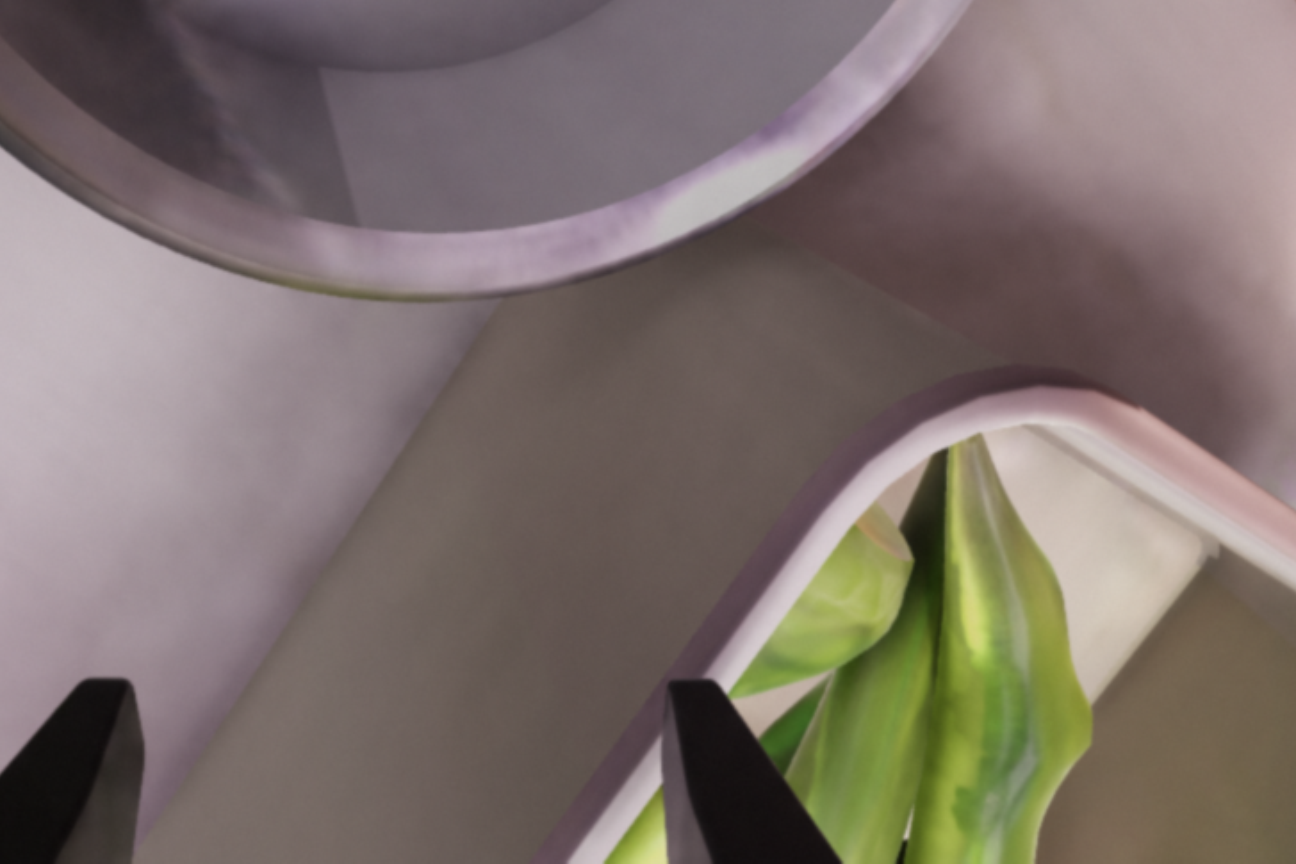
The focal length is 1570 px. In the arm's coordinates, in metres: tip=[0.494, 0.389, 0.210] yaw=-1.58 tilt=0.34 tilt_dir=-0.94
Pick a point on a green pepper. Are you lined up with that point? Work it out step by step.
Green pepper: at (1024, 754)
Going straight down, the gripper lands at: (184, 151)
Offset right in the picture ≈ 0.160 m
Offset up in the picture ≈ -0.127 m
Picture right, in the arm's axes = (cos(yaw), sin(yaw)) = (cos(-1.58), sin(-1.58)) = (-0.009, -1.000)
Picture up, in the arm's axes = (-sin(yaw), cos(yaw)) = (1.000, -0.009)
Move = offset right * picture right + offset up * picture up = 0.160 * (-0.009, -1.000) + (-0.127) * (1.000, -0.009) = (-0.128, -0.159) m
Target = tip + move = (0.494, 0.389) + (-0.128, -0.159) = (0.366, 0.230) m
Distance to move = sqrt((-0.128)^2 + (-0.159)^2) = 0.204 m
Lined up (within 0.02 m)? 0.204 >= 0.02, so no
